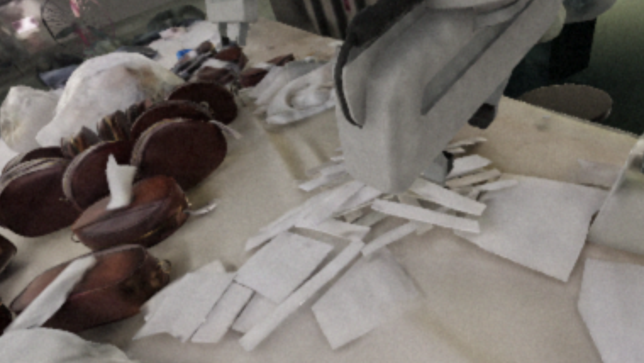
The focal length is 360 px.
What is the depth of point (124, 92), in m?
1.19
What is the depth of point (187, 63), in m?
1.36
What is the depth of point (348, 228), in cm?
57.4
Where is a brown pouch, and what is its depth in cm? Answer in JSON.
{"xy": [83, 299], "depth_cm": 56.0}
